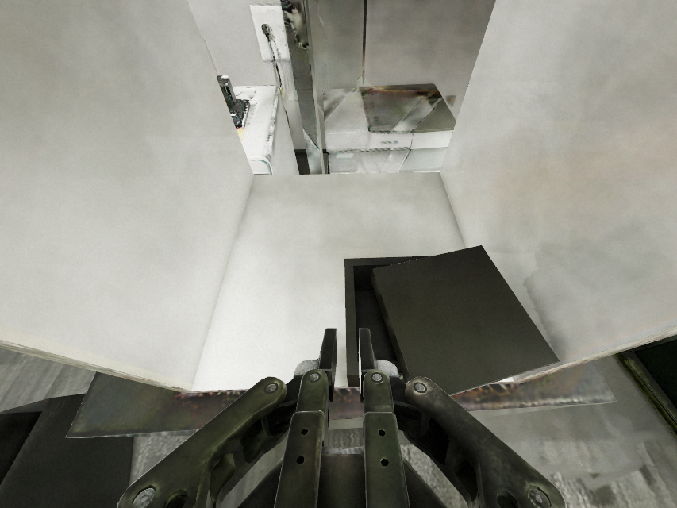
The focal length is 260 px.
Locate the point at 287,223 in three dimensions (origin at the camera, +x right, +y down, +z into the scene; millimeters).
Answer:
(-64, -41, 345)

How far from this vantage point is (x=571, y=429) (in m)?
0.599

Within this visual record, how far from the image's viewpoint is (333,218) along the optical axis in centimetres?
34.6

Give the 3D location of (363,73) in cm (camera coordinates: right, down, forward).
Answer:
(10.5, -69.7, 99.3)

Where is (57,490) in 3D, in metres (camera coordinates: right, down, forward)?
(-0.469, 0.398, 0.466)

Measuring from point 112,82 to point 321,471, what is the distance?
0.770 feet

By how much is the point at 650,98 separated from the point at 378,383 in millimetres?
185

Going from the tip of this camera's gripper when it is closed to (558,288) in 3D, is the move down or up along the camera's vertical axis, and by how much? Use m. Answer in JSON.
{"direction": "up", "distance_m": 0.031}

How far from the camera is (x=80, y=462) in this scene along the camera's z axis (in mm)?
512

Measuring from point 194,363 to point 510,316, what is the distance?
0.267 metres

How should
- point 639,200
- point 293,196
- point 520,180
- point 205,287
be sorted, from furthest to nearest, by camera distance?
point 293,196
point 205,287
point 520,180
point 639,200

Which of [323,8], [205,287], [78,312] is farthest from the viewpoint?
[323,8]

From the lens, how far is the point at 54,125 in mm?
135

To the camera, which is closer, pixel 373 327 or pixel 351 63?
pixel 373 327

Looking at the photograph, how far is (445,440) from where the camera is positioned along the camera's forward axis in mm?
108

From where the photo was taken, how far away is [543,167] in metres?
0.181

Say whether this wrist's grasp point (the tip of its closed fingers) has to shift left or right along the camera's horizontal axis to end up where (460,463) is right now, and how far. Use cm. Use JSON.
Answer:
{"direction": "right", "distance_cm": 4.1}

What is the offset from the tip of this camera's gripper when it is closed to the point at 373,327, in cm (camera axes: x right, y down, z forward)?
(2.9, 1.7, 8.8)

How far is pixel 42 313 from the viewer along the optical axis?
0.419 ft

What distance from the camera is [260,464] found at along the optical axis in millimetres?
606

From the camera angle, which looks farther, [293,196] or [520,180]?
[293,196]

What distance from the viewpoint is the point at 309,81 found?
0.743m

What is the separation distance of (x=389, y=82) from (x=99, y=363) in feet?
3.888

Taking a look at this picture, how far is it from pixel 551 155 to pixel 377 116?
79.3 cm

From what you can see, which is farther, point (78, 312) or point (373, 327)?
point (373, 327)

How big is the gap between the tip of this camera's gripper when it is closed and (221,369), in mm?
147

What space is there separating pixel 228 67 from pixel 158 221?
108.1cm
